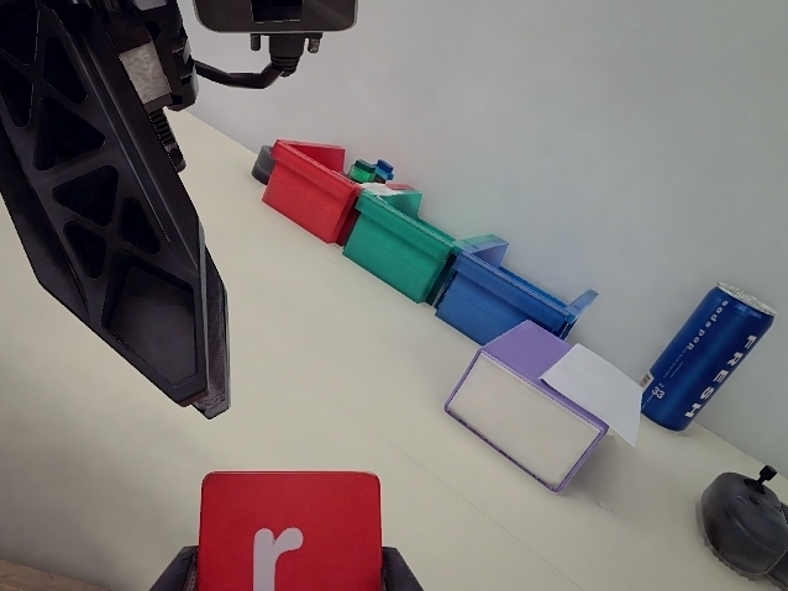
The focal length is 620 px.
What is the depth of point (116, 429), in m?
0.315
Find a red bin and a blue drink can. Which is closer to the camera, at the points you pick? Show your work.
Red bin: at (327, 198), depth ≈ 67.9 cm
Blue drink can: at (735, 317), depth ≈ 55.9 cm
Depths: 55.9 < 67.9
Answer: blue drink can
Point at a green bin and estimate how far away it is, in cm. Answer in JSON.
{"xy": [399, 242], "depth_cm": 63.9}
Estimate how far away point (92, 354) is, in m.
0.359
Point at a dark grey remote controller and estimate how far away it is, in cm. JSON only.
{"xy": [750, 534], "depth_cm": 42.0}
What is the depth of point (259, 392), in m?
0.392
